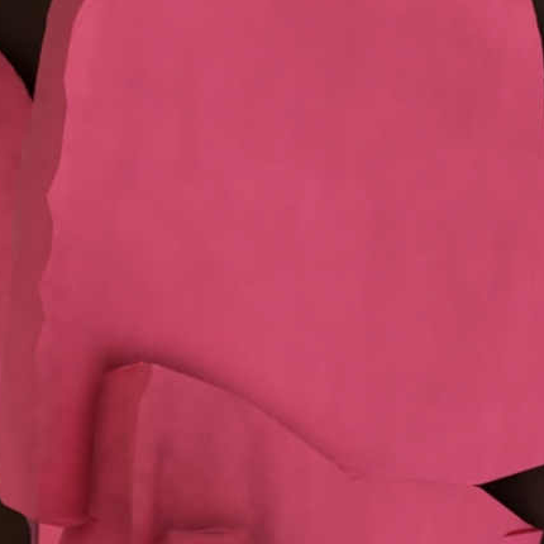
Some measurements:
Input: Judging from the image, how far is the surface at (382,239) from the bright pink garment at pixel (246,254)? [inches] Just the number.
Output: 1.0
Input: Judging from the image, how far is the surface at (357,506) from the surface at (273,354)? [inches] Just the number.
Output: 0.8
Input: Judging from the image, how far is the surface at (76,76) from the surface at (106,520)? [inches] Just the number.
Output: 1.7
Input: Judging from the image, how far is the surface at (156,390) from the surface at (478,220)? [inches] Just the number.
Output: 2.8
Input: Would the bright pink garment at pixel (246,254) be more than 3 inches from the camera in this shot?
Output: yep
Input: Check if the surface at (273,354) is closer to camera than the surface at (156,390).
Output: nope
